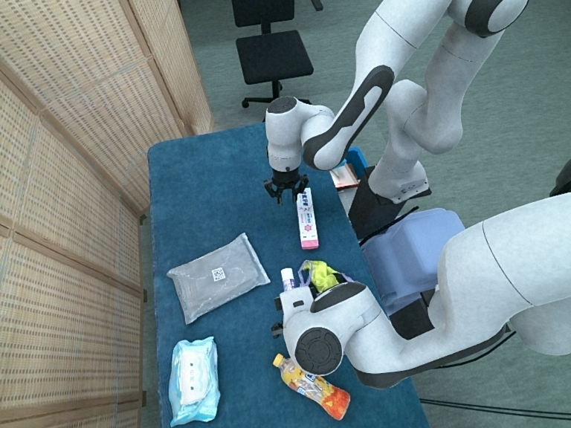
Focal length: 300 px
Q1. Can you estimate how far the grey bag at (x=244, y=270) is from the orange drink bottle at (x=296, y=381)? Roughly is fine.
A1. They're about 35 cm apart.

Q2. Am I right that the toothpaste box at (x=311, y=234) is closer to the camera than the orange drink bottle at (x=296, y=381), or not? Reply YES or NO.
A2. NO

Q3. Roughly how far is the surface at (x=459, y=239) from the wet wipes pack at (x=202, y=392) in the actual scene? Roughly is fine.
A3. 73 cm

Q4. Looking at this photo, what's the depth of the wet wipes pack at (x=202, y=392)? Roughly is fine.
A4. It's about 77 cm away.

